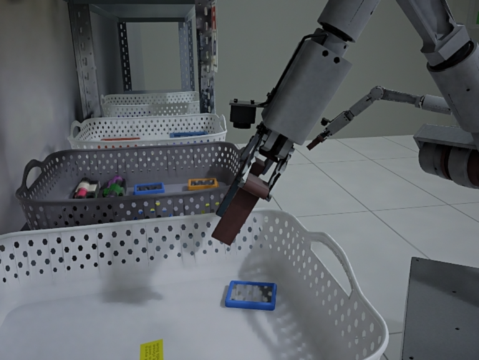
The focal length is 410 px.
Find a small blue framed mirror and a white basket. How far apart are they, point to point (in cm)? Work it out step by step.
Small blue framed mirror: pixel (261, 299), depth ≈ 43.7 cm
White basket: pixel (154, 299), depth ≈ 45.0 cm
Gap in the image plane ≈ 11.5 cm
Depth gap = 45.0 - 43.7 = 1.3 cm
Total distance = √(gap in the image plane² + depth gap²) = √(11.5² + 1.3²) = 11.6 cm
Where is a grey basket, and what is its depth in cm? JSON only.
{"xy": [173, 180], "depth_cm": 80.5}
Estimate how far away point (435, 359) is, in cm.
101.0
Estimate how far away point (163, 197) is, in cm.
55.2
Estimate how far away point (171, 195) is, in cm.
55.1
